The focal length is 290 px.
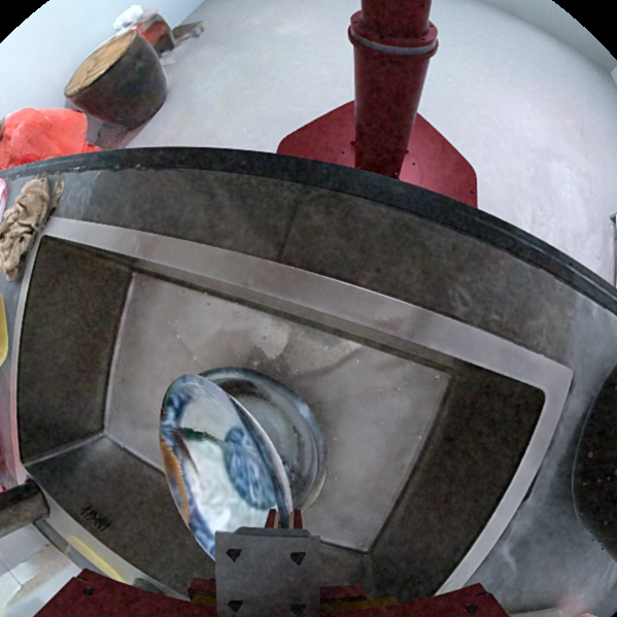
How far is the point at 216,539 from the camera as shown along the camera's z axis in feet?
0.175

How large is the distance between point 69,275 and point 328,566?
0.543 m

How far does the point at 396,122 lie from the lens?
1.537ft

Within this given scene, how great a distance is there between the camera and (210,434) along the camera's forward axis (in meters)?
0.229

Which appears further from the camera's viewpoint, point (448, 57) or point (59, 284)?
point (448, 57)

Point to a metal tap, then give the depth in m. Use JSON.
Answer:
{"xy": [28, 503], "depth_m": 0.181}

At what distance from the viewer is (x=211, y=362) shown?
1.279ft

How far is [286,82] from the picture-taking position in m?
1.103

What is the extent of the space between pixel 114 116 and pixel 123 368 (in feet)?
4.899

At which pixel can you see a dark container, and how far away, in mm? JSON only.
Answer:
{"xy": [141, 81], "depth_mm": 965}

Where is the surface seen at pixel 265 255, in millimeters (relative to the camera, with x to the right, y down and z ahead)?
(-29, -36, 194)

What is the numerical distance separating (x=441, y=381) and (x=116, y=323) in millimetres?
505

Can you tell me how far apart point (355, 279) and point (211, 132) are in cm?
132.5

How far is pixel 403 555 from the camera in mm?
239

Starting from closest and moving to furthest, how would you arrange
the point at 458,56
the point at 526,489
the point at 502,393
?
the point at 526,489, the point at 502,393, the point at 458,56

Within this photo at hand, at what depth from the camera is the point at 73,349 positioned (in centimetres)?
32.9

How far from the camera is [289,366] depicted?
1.224ft

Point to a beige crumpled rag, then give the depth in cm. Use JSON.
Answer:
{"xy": [2, 243], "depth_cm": 22.0}

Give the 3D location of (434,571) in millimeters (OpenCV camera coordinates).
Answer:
(122, 241, 171)

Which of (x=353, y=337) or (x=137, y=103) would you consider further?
(x=137, y=103)
